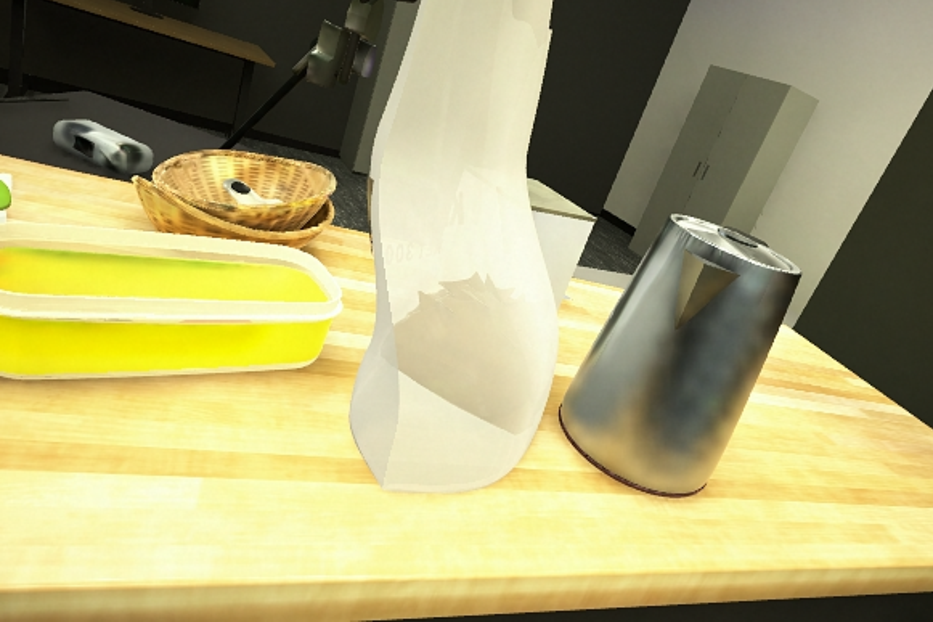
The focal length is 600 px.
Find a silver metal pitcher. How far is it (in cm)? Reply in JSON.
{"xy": [668, 356], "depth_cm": 48.2}
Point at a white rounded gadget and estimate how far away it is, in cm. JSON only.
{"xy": [114, 155], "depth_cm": 122.2}
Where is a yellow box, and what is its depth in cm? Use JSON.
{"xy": [185, 323], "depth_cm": 42.2}
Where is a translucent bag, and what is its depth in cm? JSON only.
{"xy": [444, 127], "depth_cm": 38.5}
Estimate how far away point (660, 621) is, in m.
0.490
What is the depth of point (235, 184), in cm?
67.4
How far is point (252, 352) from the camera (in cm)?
46.6
